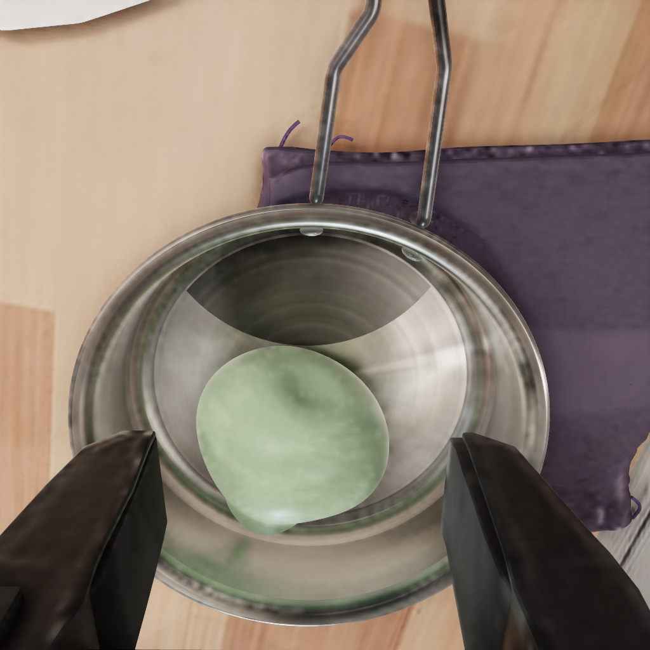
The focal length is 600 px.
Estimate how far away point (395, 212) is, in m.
0.135
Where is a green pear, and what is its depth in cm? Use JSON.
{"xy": [263, 405], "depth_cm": 11.2}
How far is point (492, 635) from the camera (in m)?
0.080
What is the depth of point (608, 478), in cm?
16.2
